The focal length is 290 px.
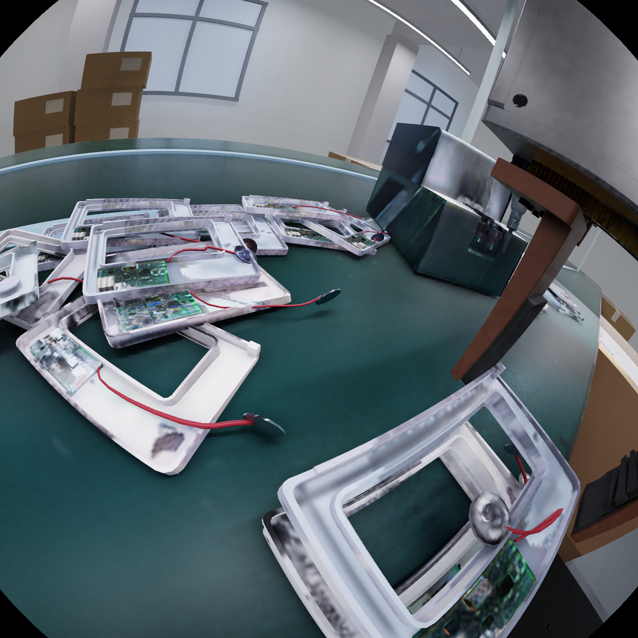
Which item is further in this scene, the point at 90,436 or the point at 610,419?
the point at 610,419

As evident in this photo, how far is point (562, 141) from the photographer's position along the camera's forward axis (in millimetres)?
41

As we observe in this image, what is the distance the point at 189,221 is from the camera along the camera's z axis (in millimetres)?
159

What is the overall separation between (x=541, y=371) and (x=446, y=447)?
0.530ft

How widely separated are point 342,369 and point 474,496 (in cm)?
8.3

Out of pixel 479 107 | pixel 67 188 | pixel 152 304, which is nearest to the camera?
pixel 152 304

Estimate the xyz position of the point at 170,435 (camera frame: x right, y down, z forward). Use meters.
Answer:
(-0.049, 0.038, 0.080)

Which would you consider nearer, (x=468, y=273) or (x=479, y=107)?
(x=468, y=273)

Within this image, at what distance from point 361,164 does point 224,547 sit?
5.213 ft

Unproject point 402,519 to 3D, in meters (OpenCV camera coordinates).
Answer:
(0.029, 0.070, 0.080)

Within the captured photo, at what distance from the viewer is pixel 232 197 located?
0.305 m

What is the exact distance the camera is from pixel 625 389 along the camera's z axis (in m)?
0.300

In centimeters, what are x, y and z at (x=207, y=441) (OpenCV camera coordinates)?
(-3.8, 4.1, 8.5)

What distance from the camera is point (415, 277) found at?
9.63 inches

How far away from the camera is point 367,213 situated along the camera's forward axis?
401 mm

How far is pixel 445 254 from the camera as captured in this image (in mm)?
239

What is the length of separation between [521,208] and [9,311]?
33.0 centimetres

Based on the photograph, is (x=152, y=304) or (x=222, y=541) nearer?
(x=222, y=541)

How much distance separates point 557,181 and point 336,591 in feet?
0.374

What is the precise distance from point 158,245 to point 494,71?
127.6 cm

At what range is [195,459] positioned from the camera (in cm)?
7.9

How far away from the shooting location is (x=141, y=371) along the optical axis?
0.097 metres

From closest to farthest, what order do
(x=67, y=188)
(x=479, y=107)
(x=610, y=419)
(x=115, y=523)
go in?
(x=115, y=523), (x=67, y=188), (x=610, y=419), (x=479, y=107)
